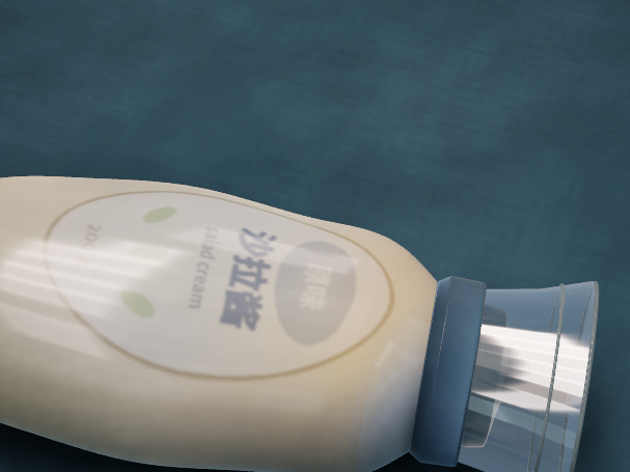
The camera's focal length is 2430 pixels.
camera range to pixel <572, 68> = 66.4 cm
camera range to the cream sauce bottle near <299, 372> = 53.8 cm
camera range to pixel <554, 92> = 65.8 cm
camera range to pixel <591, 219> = 63.0 cm
